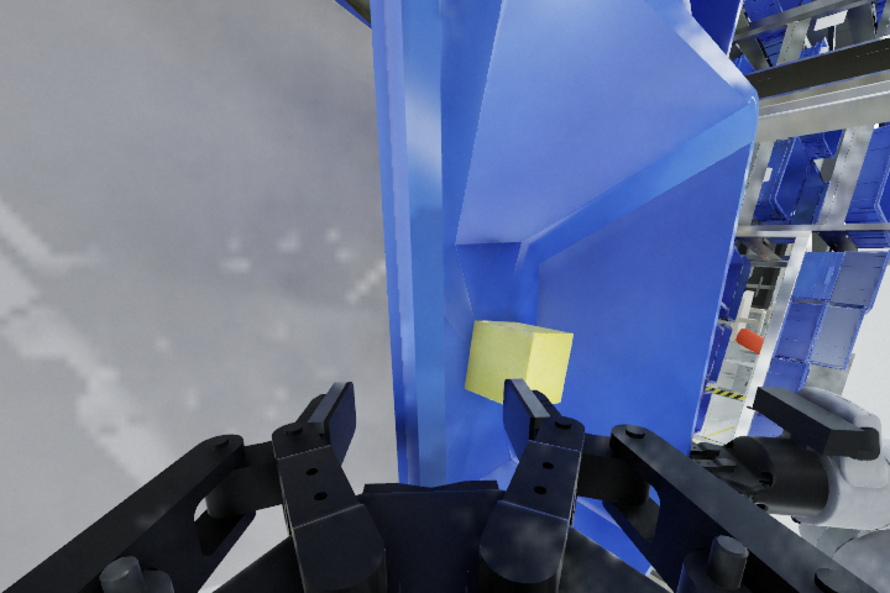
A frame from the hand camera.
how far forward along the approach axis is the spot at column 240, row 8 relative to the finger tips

~18.4 cm

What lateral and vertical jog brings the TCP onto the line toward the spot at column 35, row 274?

left by 24.2 cm, up by 4.5 cm

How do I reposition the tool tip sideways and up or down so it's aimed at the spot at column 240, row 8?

left by 13.3 cm, up by 22.6 cm

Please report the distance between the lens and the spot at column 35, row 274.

~22.3 cm

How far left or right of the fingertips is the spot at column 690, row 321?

right by 23.9 cm

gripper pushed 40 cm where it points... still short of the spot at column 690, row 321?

no

